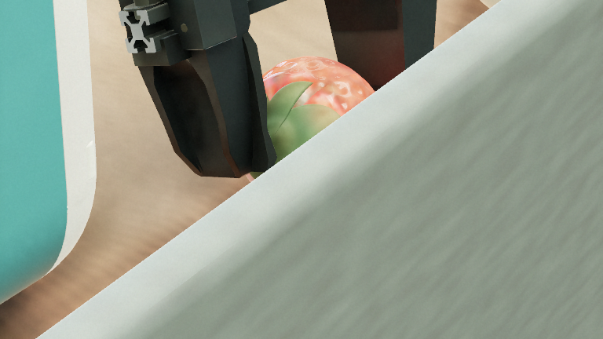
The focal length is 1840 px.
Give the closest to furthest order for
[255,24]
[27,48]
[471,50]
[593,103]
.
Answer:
[471,50] < [593,103] < [27,48] < [255,24]

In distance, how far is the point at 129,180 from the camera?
482 millimetres

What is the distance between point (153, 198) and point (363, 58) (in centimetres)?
6.7

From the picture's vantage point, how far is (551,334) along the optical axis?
15.90 inches

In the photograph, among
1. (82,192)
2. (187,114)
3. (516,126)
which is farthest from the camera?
(187,114)

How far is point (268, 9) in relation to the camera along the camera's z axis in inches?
21.84

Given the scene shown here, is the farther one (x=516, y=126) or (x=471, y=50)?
(x=516, y=126)

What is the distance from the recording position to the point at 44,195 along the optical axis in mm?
394

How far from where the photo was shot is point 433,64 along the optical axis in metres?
0.269

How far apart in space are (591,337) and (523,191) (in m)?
0.118

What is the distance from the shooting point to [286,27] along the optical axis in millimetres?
547

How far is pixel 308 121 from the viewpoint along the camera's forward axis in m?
0.449

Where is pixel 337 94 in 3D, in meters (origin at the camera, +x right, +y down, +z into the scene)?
(0.009, -0.018, 0.451)

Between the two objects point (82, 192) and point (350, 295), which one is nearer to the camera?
point (350, 295)

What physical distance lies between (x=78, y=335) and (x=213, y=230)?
2.6 centimetres

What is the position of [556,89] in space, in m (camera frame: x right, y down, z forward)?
(0.043, -0.013, 0.308)

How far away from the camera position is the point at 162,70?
1.452 feet

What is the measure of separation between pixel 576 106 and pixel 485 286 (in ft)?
0.131

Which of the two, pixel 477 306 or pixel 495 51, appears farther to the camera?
pixel 477 306

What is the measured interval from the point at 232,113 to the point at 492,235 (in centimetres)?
12.2

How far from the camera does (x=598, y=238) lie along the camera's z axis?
391mm

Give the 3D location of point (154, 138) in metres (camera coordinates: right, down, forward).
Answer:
(-0.040, -0.008, 0.498)

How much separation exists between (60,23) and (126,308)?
16.4cm
